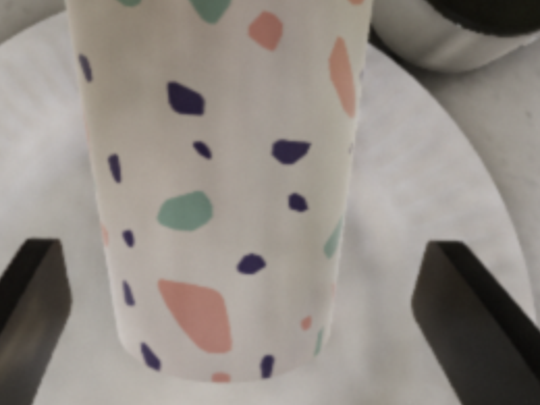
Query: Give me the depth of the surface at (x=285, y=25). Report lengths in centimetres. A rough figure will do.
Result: About 7cm from the camera.
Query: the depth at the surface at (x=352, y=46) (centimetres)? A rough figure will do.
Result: Depth: 9cm.
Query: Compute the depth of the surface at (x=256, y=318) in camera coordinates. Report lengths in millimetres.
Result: I'd estimate 91mm.
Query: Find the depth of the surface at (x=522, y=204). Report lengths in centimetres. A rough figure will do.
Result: Around 17cm.
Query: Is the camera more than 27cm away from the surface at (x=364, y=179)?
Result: No
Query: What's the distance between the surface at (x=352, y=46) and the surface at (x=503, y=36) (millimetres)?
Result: My estimate is 77mm.
